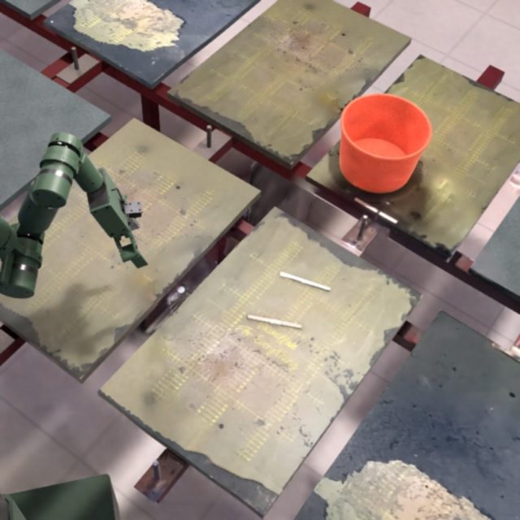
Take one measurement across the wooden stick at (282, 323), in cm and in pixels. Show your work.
Physical size ≈ 12.5 cm
Opposite edges: (246, 316), (302, 327)
Size in pixels = √((302 − 246)² + (327 − 316)²) = 57 px
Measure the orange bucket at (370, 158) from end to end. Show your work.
Physical size ≈ 24.9 cm
Opposite edges: (384, 193), (387, 94)
Size in pixels = √((387 − 384)² + (193 − 94)²) = 99 px
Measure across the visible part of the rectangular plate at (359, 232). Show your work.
Physical size ≈ 6.1 cm
Opposite edges: (352, 227), (371, 242)
Size in pixels = √((371 − 352)² + (242 − 227)²) = 24 px
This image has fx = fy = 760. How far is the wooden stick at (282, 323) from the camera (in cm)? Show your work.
Distance = focal length × physical size / size in pixels = 760 × 12.5 / 57 = 166.7 cm
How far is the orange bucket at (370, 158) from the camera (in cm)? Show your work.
Distance = focal length × physical size / size in pixels = 760 × 24.9 / 99 = 191.2 cm
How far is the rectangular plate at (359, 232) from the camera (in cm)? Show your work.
Distance = focal length × physical size / size in pixels = 760 × 6.1 / 24 = 193.2 cm
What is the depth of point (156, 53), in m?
2.15
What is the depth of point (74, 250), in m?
1.75
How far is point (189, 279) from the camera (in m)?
2.83
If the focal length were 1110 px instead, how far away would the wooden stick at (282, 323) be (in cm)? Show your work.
Distance = focal length × physical size / size in pixels = 1110 × 12.5 / 57 = 243.4 cm
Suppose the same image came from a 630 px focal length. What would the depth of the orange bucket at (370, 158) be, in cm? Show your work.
Distance = focal length × physical size / size in pixels = 630 × 24.9 / 99 = 158.5 cm
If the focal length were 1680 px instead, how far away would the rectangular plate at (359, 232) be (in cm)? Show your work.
Distance = focal length × physical size / size in pixels = 1680 × 6.1 / 24 = 427.0 cm
